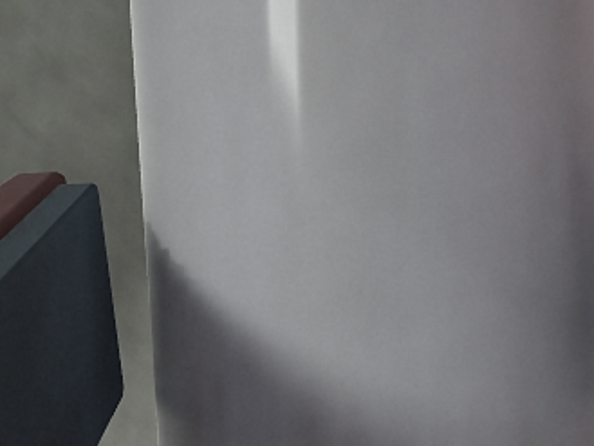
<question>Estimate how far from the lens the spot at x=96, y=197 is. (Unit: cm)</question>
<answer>~10.4 centimeters</answer>
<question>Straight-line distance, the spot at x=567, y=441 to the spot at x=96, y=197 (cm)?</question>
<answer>~4.3 centimeters</answer>
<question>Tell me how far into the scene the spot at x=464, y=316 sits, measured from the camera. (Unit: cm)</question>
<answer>~8.8 centimeters</answer>
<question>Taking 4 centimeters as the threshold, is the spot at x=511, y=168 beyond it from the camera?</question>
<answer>yes</answer>
